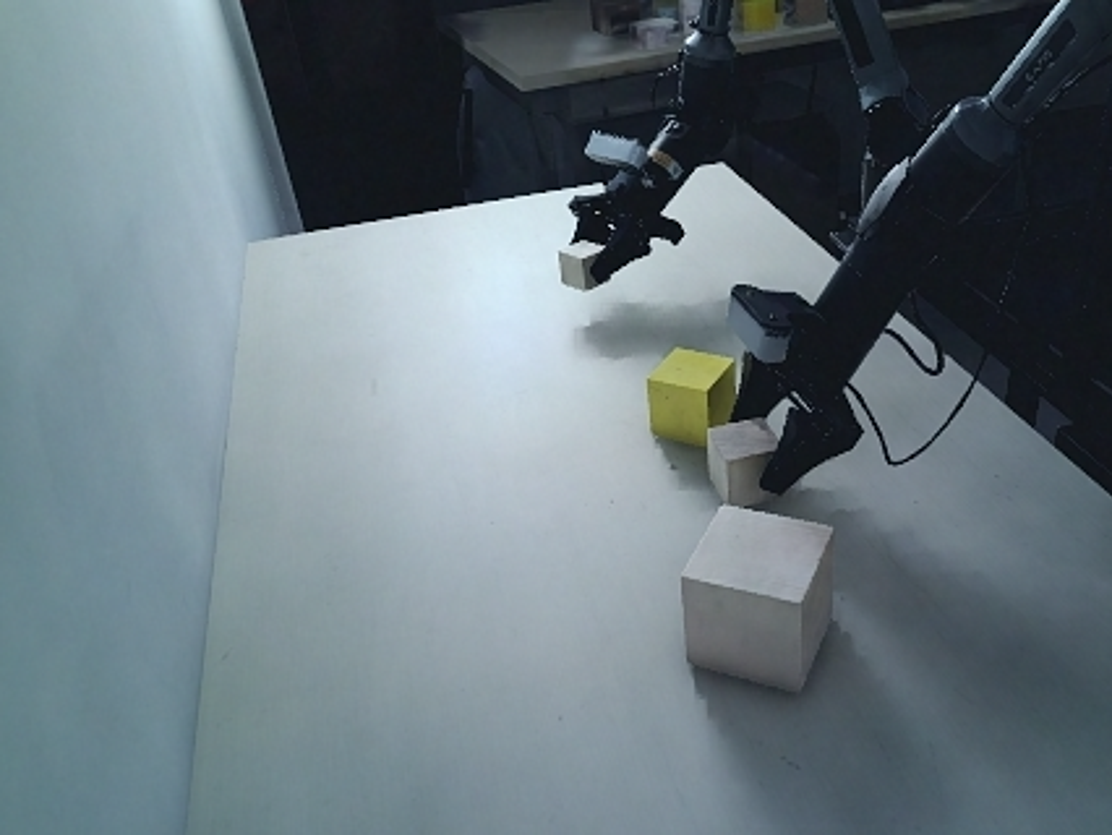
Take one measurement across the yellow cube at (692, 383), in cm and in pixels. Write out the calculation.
Physical size ~ 8.2 cm
Edges: (681, 440), (699, 352)
Apparent size = sqrt((699 - 681)**2 + (440 - 352)**2) = 90 px
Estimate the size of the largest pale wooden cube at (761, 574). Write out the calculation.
Physical size ~ 11.0 cm
Edges: (736, 675), (777, 514)
Apparent size = sqrt((777 - 736)**2 + (675 - 514)**2) = 166 px
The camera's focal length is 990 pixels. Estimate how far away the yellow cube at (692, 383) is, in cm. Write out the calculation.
Distance from the camera = focal length * physical size / apparent size = 990 * 8.2 / 90 = 90.2 cm
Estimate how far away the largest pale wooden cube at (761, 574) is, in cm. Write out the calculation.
Distance from the camera = focal length * physical size / apparent size = 990 * 11.0 / 166 = 65.6 cm
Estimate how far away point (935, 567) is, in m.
0.741
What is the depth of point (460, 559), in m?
0.781
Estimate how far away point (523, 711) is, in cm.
65.1
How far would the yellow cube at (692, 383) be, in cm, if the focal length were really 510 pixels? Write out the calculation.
Distance from the camera = focal length * physical size / apparent size = 510 * 8.2 / 90 = 46.5 cm
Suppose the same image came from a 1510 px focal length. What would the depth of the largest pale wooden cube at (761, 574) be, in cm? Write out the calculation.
Distance from the camera = focal length * physical size / apparent size = 1510 * 11.0 / 166 = 100.1 cm
